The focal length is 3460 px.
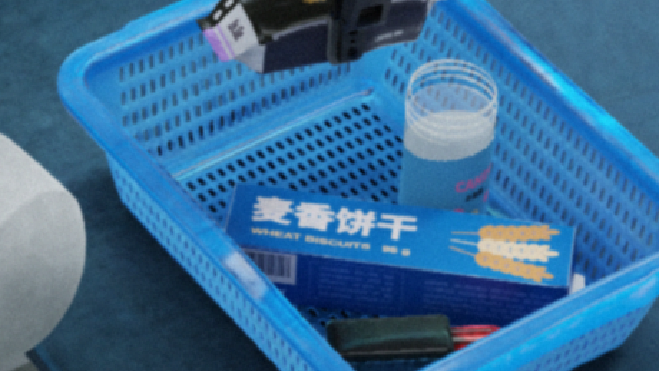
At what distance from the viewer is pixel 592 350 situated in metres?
2.030

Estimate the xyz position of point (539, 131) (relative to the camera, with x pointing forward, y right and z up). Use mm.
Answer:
(2096, 127, 33)

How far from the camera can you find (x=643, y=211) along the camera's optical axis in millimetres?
2035

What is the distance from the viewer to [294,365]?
2002mm

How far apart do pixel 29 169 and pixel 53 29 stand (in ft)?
2.208

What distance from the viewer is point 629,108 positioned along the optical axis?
7.292ft

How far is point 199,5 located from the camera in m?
2.121

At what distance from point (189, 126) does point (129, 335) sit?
0.159m

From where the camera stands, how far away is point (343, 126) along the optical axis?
2.192m

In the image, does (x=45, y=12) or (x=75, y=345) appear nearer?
(x=75, y=345)

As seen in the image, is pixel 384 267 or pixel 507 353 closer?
pixel 507 353

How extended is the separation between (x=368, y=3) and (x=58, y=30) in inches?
13.30

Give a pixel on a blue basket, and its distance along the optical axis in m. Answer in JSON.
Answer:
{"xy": [510, 363], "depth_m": 1.919}

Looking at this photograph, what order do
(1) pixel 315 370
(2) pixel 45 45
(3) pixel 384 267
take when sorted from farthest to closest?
1. (2) pixel 45 45
2. (3) pixel 384 267
3. (1) pixel 315 370

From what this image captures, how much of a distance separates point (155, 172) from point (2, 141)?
1.358 ft

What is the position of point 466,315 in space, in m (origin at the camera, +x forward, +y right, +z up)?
(2.060, 0.081, -0.078)

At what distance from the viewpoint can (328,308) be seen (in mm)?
2073

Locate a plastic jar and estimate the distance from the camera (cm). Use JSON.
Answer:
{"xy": [449, 146], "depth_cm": 205.7}

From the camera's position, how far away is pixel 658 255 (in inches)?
77.79

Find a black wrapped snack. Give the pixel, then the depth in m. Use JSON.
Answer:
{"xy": [260, 15], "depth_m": 2.031}
